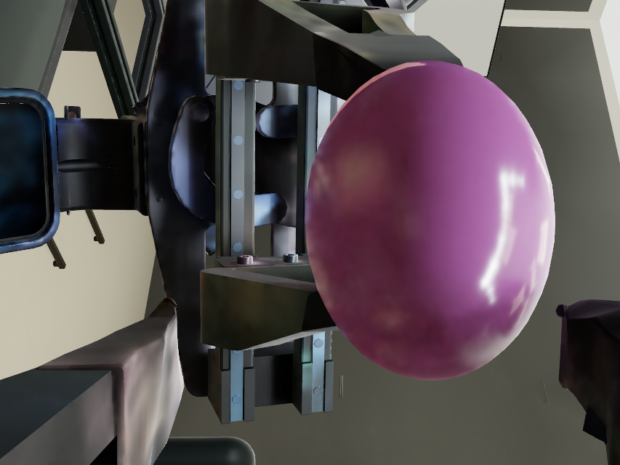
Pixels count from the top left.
Input: How far to go forward till I'm level with the spot at pixel (267, 118)? [centimeters]
Output: Approx. 12.1 centimetres.
Input: Are my finger tips less than 30 centimetres off from the spot at pixel (270, 130)?
Output: Yes.
Input: What's the remaining forward stroke to the spot at pixel (64, 120)? [centimeters]
Output: Approx. 12.7 centimetres.
Input: how far sideways is the spot at pixel (64, 120) from the tool tip
[centimeters]
Output: Left: 8.9 centimetres.
Input: Looking at the image, how far left or right of the fingertips is the spot at pixel (267, 118)? [centimeters]
Output: Left: 2.7 centimetres.
